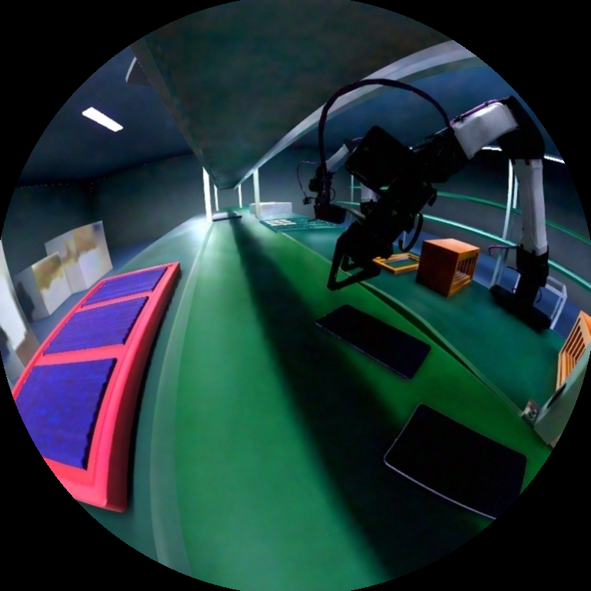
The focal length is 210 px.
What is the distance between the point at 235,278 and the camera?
0.500 m

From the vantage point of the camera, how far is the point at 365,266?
24.4 cm

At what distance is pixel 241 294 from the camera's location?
426 mm

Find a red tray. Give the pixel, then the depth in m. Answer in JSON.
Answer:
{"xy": [93, 339], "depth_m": 0.217}

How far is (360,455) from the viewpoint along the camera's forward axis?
142mm

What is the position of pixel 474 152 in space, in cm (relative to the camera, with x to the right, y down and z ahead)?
(25.9, -20.7, 16.6)

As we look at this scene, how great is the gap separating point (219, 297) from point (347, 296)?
0.264 m

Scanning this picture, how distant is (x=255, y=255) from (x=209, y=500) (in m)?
0.648

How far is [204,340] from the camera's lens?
292 mm

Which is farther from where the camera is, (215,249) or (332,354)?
(215,249)

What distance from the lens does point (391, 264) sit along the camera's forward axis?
0.576 meters

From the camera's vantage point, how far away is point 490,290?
35.7cm

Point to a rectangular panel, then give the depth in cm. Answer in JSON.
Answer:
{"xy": [408, 362], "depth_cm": 23.4}

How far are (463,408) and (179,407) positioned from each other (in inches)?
12.91

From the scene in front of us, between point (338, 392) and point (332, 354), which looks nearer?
point (338, 392)

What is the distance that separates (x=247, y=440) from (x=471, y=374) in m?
0.294

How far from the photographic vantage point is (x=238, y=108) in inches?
13.82

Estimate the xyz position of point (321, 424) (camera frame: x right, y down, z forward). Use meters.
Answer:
(0.025, 0.127, 0.176)

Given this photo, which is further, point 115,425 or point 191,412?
point 191,412
